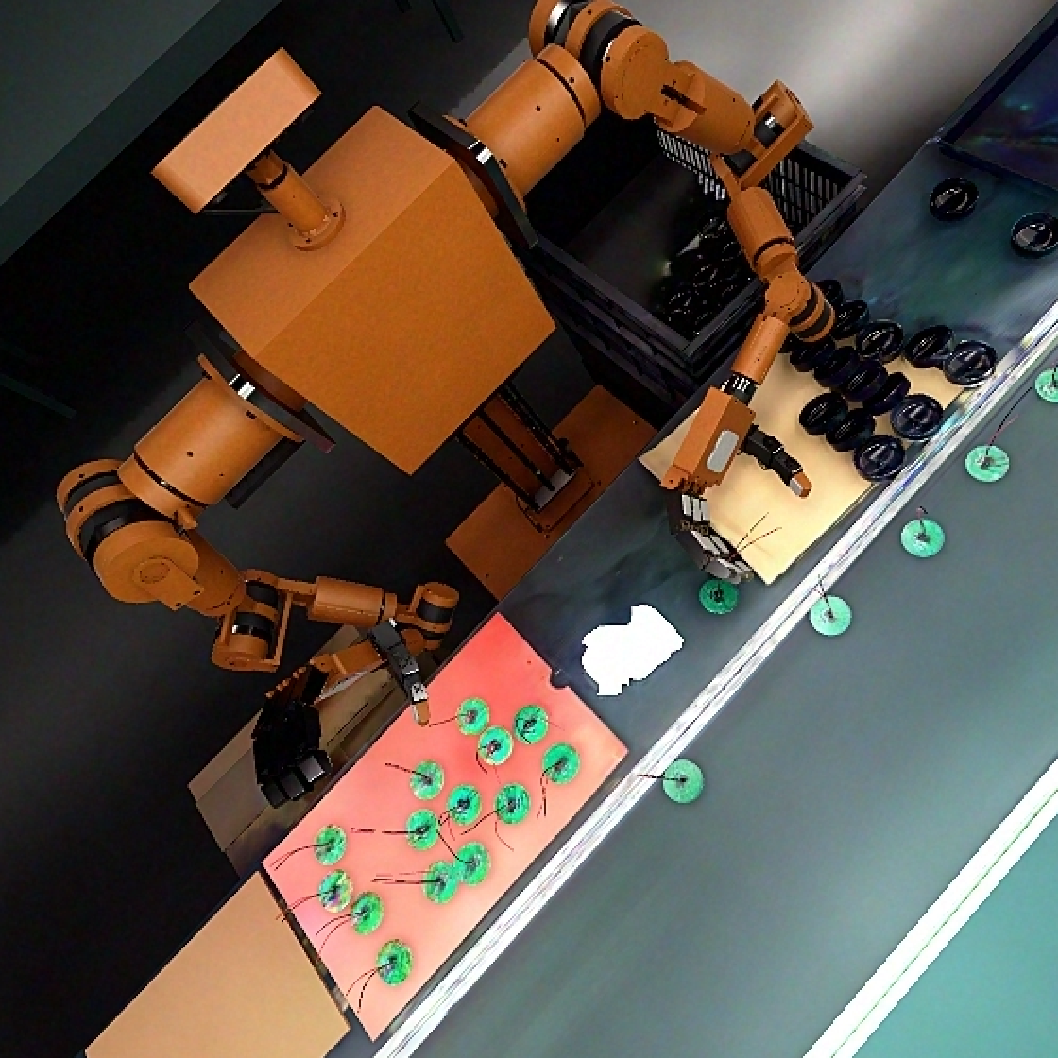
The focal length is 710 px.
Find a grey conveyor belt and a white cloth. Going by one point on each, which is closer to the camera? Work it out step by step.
Grey conveyor belt: at (698, 941), depth: about 97.2 cm
White cloth: at (618, 662), depth: about 110.5 cm
Comparison: 97.2 < 110.5
Closer: grey conveyor belt
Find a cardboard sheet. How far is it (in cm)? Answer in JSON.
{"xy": [186, 1028], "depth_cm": 110.8}
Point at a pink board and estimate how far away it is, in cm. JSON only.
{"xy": [501, 656], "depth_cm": 117.3}
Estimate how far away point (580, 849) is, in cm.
104.4
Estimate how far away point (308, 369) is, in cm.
77.9
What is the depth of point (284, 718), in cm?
95.2
